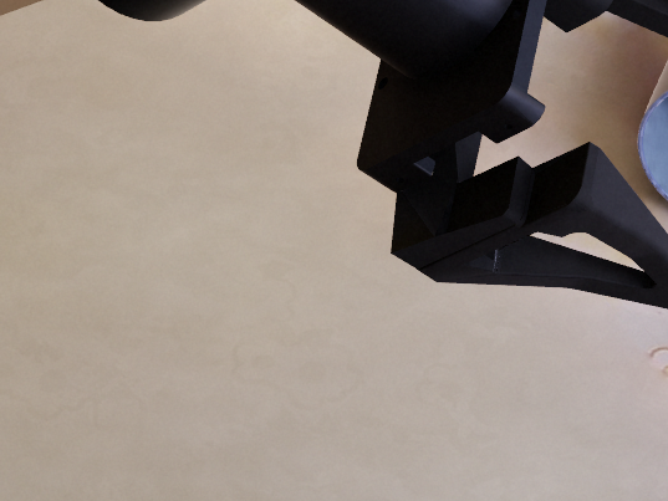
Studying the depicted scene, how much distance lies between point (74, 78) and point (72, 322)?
13.1 centimetres

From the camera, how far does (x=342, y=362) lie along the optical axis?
146.1 centimetres

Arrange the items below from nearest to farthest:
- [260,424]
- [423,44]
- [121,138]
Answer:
1. [423,44]
2. [260,424]
3. [121,138]

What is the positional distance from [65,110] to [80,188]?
4.4 cm

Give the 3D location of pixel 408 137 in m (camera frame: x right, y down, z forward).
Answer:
(0.021, -0.031, 1.114)

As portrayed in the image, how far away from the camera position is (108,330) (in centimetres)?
147.1

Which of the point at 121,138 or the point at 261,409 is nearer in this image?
the point at 261,409

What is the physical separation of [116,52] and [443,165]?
1.519 feet

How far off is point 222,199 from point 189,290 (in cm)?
4.9

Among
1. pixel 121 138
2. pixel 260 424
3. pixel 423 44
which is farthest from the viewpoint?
pixel 121 138

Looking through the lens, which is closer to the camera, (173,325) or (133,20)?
(173,325)

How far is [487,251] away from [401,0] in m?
0.075

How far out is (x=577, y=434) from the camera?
1437 millimetres

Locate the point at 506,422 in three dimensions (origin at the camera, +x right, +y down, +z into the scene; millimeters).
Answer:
(62, 62, 1441)

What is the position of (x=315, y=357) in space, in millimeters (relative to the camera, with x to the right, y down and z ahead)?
(-7, 39, 1462)

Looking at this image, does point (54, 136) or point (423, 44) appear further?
point (54, 136)

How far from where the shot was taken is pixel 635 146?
154.1 cm

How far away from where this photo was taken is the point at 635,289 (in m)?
1.147

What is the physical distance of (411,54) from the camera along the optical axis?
1113 mm

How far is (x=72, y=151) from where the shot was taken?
5.042ft

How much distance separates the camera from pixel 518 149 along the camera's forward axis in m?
1.539

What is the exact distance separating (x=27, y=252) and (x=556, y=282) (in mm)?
397

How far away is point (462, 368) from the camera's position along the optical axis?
145.9cm
